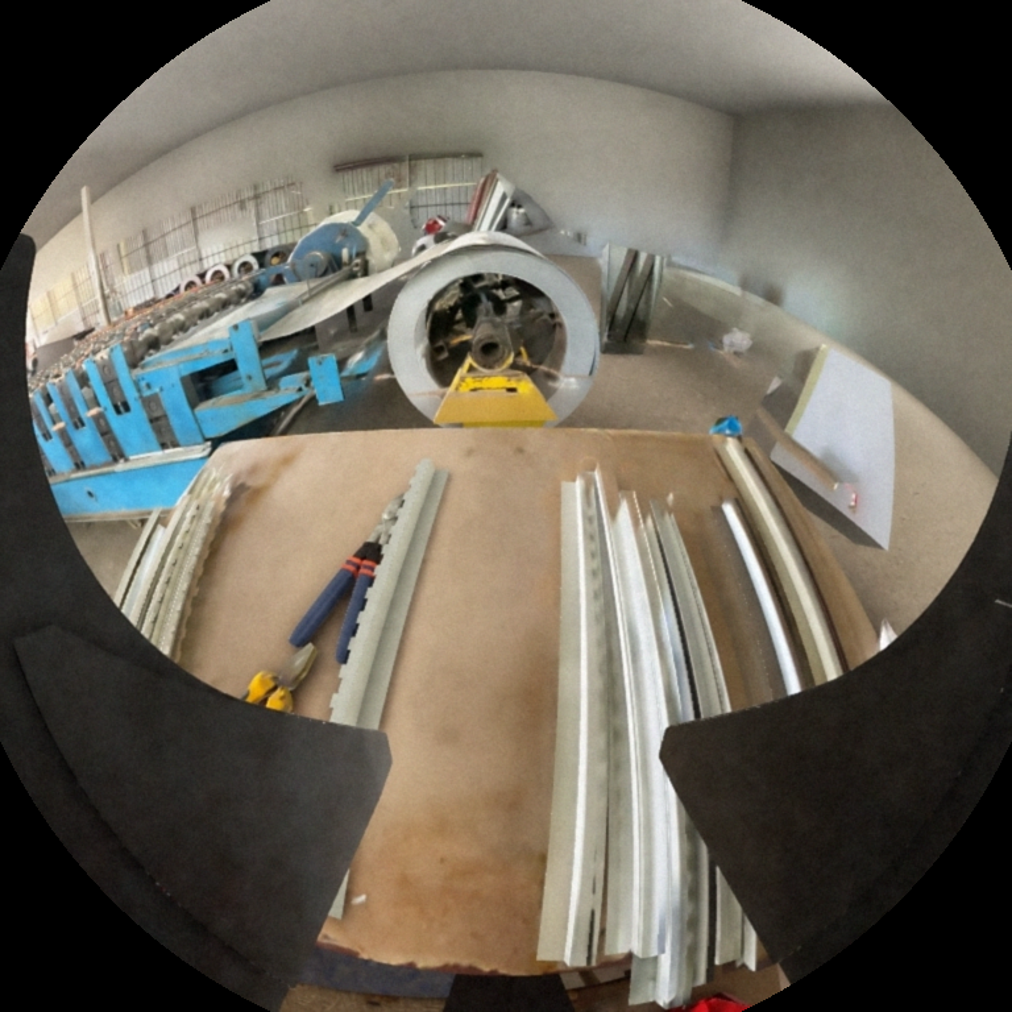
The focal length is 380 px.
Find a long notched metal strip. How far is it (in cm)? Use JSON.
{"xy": [360, 672], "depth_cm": 32.2}
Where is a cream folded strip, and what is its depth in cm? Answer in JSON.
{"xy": [750, 485], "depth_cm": 53.9}
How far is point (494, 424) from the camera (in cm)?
124.7
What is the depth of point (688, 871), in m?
0.177
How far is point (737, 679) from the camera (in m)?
0.302
